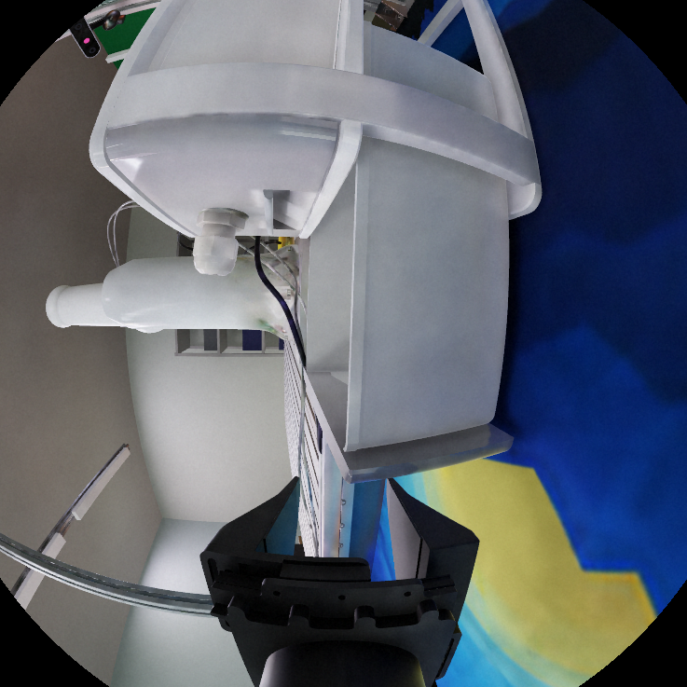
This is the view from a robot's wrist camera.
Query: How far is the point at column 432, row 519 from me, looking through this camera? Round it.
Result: 10 cm.
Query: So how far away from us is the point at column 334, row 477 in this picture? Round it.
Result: 29 cm.
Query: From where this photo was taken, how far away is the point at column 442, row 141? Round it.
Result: 9 cm.
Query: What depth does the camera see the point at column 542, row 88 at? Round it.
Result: 8 cm.
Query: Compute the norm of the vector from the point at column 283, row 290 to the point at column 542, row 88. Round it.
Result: 41 cm.
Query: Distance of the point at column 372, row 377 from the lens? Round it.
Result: 11 cm.
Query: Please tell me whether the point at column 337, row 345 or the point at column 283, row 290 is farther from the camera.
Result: The point at column 283, row 290.
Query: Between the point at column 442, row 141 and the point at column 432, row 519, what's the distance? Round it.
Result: 15 cm.
